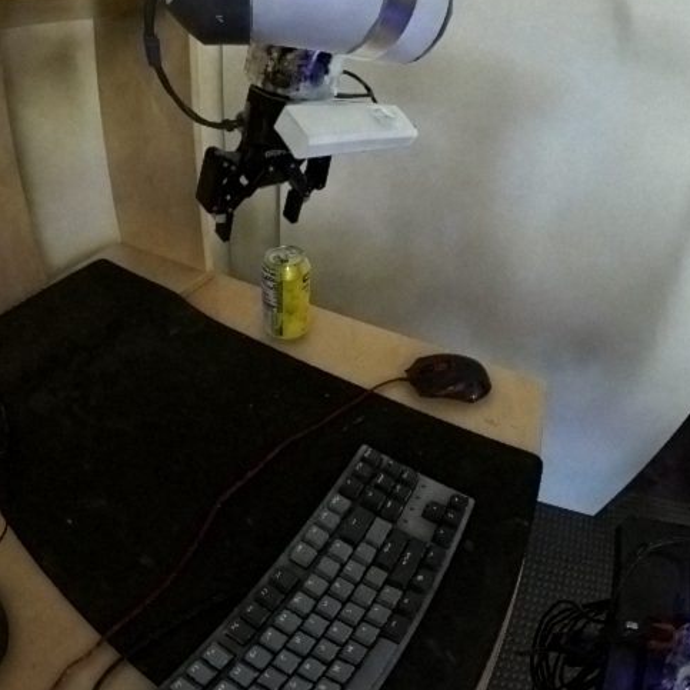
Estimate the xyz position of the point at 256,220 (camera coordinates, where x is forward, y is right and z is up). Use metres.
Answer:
(1.047, -0.246, 0.346)

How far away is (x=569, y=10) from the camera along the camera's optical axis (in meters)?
0.434

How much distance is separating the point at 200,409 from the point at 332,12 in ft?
1.374

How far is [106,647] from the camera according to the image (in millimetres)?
228

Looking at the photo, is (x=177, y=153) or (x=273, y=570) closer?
(x=273, y=570)

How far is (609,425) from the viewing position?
2.960 feet

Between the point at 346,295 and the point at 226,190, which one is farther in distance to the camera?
the point at 346,295

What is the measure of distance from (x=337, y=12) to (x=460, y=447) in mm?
431

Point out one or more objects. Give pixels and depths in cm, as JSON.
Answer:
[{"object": "black desk mat", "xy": [167, 429], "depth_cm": 41.5}, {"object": "yellow can", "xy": [292, 269], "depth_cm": 48.2}]

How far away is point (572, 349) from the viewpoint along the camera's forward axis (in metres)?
0.833

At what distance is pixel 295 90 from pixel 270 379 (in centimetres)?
34.1

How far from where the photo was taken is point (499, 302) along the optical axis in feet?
2.773

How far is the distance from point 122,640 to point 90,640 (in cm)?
3.1

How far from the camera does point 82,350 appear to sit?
45.6cm

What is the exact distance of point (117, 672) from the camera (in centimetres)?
21.5

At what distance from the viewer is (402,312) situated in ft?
3.179

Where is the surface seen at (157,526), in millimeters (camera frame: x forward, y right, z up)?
(328, -172, -183)

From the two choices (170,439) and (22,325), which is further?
(22,325)
